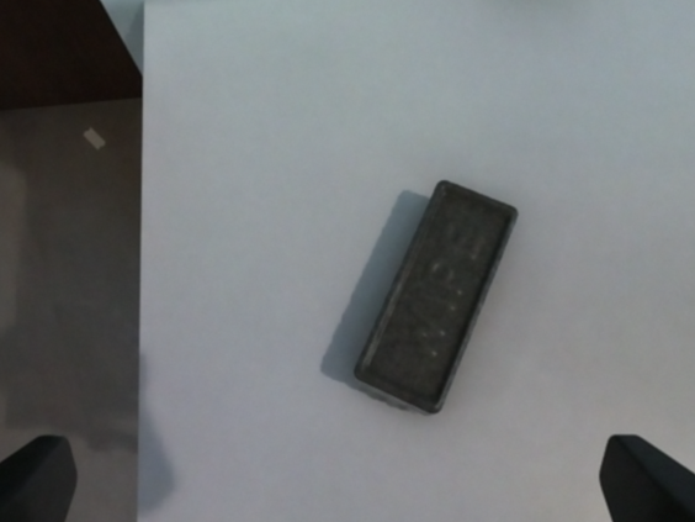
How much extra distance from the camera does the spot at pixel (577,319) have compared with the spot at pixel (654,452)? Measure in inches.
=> 9.9 inches
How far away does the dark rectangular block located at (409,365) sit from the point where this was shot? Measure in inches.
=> 11.7 inches
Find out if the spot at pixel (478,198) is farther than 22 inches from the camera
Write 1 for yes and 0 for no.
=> 0
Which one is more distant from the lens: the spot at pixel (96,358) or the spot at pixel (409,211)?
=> the spot at pixel (96,358)
